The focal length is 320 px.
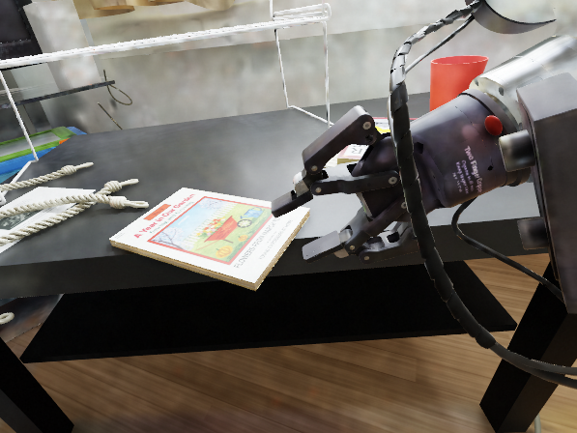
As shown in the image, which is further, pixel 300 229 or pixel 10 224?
pixel 10 224

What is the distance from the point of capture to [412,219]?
177 millimetres

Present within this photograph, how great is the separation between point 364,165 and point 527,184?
26.1cm

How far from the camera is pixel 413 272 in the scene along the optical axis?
2.062 feet

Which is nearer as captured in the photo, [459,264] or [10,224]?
[10,224]

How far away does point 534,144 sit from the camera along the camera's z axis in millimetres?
176

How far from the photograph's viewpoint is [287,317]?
54.3 centimetres

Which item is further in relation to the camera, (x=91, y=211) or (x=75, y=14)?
(x=75, y=14)

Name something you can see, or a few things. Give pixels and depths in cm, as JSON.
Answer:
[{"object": "book", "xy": [226, 253], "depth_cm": 31.0}, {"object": "white wire shelf rack", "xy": [39, 59], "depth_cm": 38.8}]

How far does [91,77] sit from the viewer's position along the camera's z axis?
88.5cm

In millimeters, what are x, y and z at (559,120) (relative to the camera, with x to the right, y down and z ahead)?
(116, -41, 160)

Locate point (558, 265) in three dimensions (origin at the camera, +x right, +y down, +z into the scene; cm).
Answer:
(15.6, 3.0, 21.1)

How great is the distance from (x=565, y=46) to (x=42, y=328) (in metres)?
0.763

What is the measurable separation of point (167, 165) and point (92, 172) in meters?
0.143

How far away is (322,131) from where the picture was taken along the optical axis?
25.11 inches

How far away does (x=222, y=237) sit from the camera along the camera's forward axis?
334 millimetres

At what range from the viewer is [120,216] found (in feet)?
1.324

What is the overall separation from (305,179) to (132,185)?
34.6 centimetres
